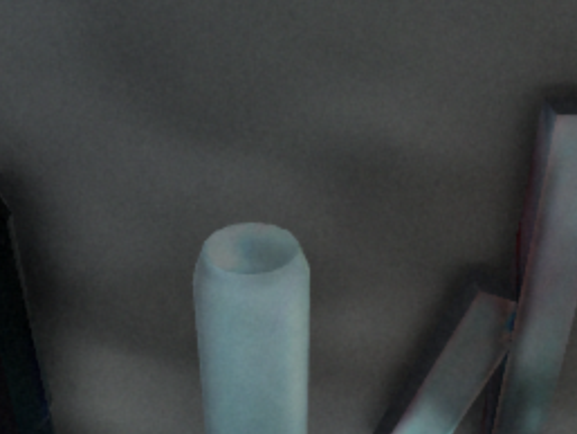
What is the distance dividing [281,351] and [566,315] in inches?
2.77

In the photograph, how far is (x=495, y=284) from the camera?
150mm

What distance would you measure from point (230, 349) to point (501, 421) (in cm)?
8.3

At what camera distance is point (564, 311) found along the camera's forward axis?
14.8 centimetres

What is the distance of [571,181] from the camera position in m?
0.134

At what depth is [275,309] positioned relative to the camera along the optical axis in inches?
3.89

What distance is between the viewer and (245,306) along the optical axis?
0.098 metres

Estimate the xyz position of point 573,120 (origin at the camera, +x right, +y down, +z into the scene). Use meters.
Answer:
(0.046, -0.015, 0.129)

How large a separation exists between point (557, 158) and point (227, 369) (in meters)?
0.067

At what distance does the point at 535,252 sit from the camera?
142mm

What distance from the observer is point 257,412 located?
0.351 ft

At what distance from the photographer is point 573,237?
0.140m

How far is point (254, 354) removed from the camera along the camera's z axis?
102mm

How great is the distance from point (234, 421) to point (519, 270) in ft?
0.217

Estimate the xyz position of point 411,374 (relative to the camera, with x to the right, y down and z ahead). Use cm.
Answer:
(2.6, 3.3, 16.4)

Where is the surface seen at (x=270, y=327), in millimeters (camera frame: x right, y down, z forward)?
(-2, 14, 100)
